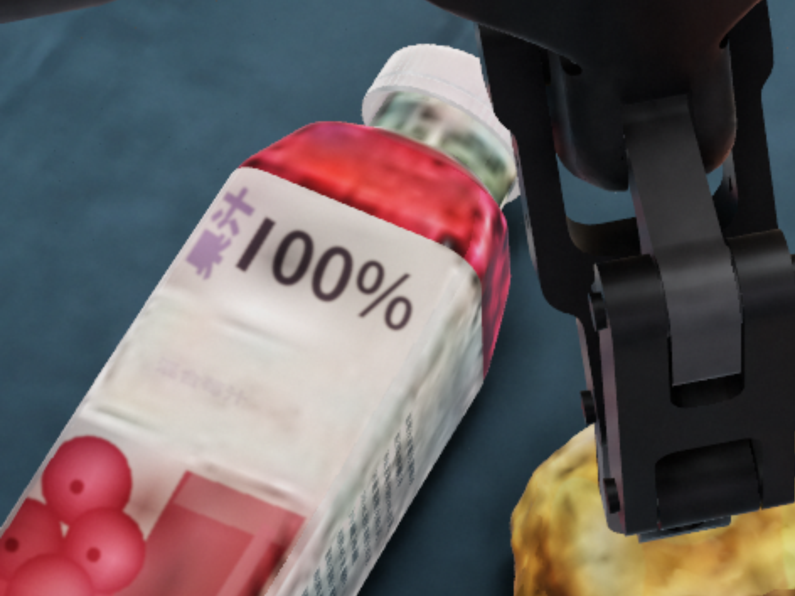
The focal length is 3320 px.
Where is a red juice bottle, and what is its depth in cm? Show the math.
Position in the image: (258, 539)
Endpoints: (88, 390), (377, 558)
Apparent span = sqrt((377 - 88)**2 + (558 - 390)**2) = 334 px
True span ~ 6.9 cm
Distance from the camera = focal length * true span / apparent span = 3320 * 6.9 / 334 = 68.6 cm
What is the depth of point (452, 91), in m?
0.69
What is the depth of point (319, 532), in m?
0.64
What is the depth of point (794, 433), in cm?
44.5
